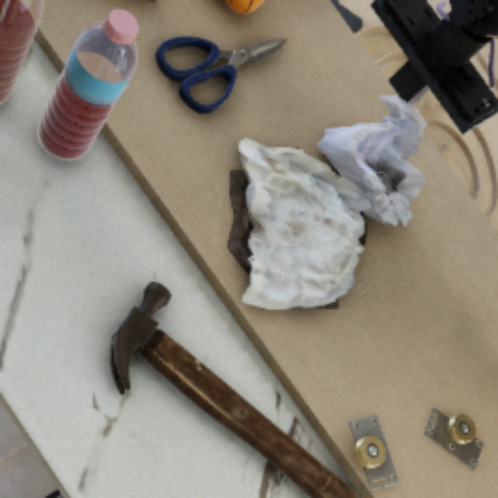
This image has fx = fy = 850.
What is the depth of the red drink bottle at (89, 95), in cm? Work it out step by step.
Actual size ~ 5.1 cm
Edges: (60, 77), (111, 108)
Apparent size = sqrt((111 - 60)**2 + (108 - 77)**2) = 60 px
Distance from the camera = focal length * actual size / apparent size = 850 * 5.1 / 60 = 72.2 cm
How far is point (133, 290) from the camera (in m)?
0.825
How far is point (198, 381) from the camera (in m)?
0.795
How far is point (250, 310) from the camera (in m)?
0.856
